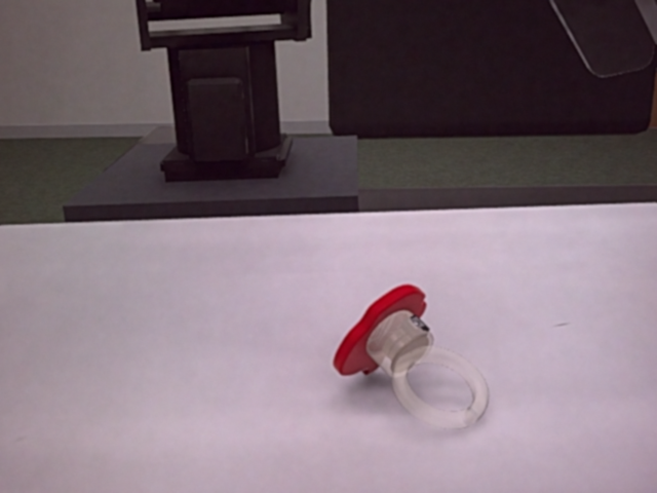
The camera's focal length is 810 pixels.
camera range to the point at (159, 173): 44 centimeters
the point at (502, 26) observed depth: 105 centimeters
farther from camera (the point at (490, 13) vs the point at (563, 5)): The point at (490, 13)
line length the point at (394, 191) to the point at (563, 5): 90 centimeters
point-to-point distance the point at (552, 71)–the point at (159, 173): 76 centimeters
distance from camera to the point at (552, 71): 106 centimeters
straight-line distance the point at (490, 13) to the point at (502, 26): 2 centimeters
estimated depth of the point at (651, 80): 107 centimeters
